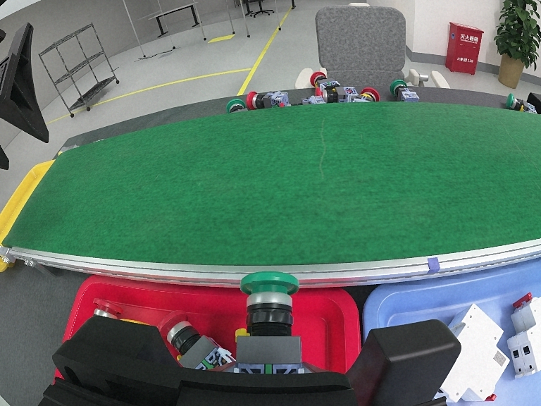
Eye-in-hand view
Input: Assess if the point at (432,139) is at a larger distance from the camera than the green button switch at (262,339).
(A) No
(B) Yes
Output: (B)
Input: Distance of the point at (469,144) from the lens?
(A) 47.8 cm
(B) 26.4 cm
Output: (B)
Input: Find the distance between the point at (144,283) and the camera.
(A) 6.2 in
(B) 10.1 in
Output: (B)
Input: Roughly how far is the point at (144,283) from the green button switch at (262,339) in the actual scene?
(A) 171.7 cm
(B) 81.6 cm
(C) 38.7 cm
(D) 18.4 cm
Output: (D)
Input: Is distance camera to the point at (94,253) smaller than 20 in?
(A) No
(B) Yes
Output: (B)
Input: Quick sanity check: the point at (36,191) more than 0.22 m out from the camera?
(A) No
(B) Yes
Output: (B)
